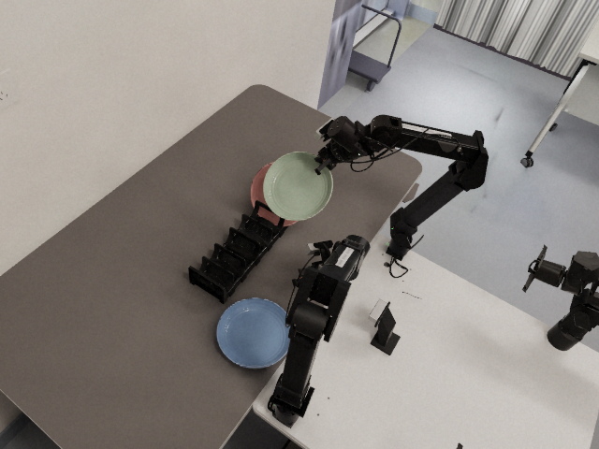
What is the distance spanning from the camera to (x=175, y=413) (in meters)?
1.131

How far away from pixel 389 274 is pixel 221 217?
0.541 metres

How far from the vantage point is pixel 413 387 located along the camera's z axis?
1232 millimetres

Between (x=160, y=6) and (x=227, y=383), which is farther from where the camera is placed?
(x=160, y=6)

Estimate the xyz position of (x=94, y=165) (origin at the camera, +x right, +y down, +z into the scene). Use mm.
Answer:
(-602, -174, 1411)

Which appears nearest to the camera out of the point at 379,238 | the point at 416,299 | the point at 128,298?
the point at 128,298

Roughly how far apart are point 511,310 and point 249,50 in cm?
126.9

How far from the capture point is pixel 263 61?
1.960m

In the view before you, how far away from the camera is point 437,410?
120.2 centimetres

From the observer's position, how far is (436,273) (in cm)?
146.5

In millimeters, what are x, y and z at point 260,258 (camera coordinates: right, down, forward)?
(-114, 100, 1427)

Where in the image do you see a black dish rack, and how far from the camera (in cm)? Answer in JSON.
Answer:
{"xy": [232, 263], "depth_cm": 140.6}

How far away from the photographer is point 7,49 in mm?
1012

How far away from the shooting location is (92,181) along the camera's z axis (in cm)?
144.0

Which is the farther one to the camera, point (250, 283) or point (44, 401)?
point (250, 283)

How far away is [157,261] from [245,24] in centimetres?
90.8

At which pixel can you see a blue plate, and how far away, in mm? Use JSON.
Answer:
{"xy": [242, 332], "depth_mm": 1274}

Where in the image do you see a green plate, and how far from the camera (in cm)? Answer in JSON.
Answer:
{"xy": [303, 186], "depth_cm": 137.3}

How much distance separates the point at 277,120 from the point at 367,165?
0.386 meters

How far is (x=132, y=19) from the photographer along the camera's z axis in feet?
4.156
